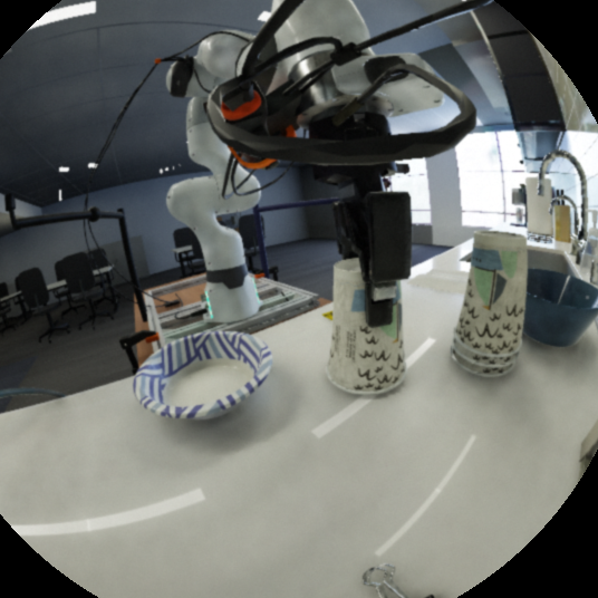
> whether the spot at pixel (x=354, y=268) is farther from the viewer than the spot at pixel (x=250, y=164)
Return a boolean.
true
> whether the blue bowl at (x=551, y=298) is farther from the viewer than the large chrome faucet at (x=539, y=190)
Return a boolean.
false
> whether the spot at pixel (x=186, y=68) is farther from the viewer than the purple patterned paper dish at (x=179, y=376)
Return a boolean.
true
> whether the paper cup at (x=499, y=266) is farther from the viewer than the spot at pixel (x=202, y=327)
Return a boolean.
false
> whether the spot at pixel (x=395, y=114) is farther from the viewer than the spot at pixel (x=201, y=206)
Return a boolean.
false
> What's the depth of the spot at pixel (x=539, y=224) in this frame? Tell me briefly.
The range from the camera to the spot at pixel (x=539, y=224) is 78.1 centimetres.
